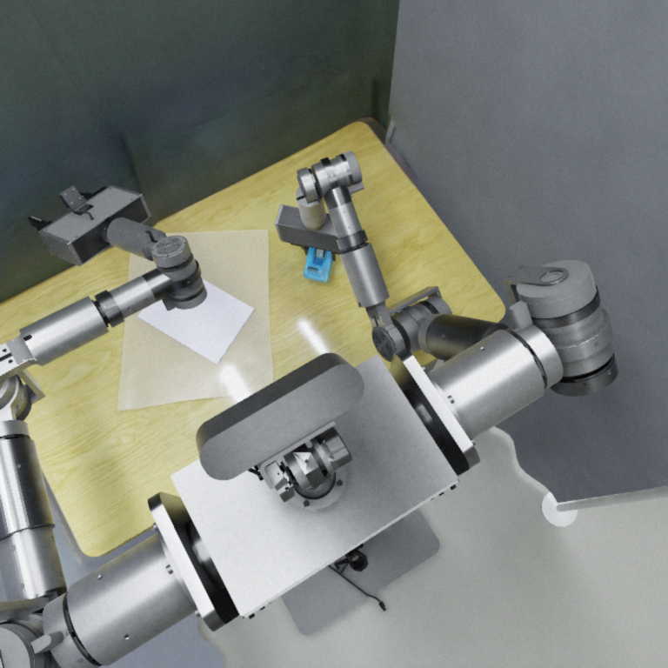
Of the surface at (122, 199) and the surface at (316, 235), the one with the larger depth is the surface at (316, 235).
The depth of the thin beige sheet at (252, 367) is 1.34 meters.
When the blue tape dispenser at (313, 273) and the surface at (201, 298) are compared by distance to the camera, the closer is the surface at (201, 298).
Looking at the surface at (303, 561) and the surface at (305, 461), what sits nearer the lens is the surface at (305, 461).
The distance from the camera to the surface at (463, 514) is 1.95 meters.
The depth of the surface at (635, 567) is 1.89 meters.
